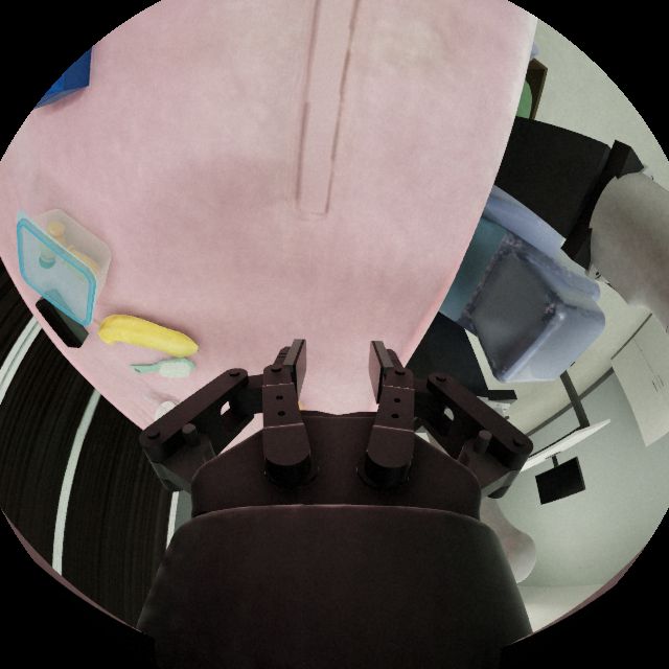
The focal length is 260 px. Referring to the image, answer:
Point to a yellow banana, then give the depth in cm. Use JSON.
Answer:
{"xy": [166, 341], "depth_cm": 30.1}

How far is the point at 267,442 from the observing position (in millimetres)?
62

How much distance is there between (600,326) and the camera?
0.956 feet

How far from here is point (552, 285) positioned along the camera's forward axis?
302 millimetres

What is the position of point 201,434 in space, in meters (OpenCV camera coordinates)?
(-0.049, 0.036, 0.081)

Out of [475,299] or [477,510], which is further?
[475,299]

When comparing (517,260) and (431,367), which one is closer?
(517,260)

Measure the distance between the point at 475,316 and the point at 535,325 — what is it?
0.175 m

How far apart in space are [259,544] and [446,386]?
9.8cm

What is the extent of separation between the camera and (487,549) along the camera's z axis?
0.079ft

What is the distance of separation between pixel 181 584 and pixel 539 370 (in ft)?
1.785

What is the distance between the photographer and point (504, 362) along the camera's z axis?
390 mm

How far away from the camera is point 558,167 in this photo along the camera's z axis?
7.65 inches

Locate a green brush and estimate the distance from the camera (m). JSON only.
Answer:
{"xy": [186, 366], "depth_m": 0.376}

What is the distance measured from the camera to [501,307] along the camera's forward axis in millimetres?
406

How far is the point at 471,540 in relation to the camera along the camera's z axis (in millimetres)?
25

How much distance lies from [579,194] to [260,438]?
0.380 meters

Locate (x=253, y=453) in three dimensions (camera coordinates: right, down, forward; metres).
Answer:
(-0.024, 0.035, 0.068)

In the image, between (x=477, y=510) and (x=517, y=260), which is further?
(x=517, y=260)
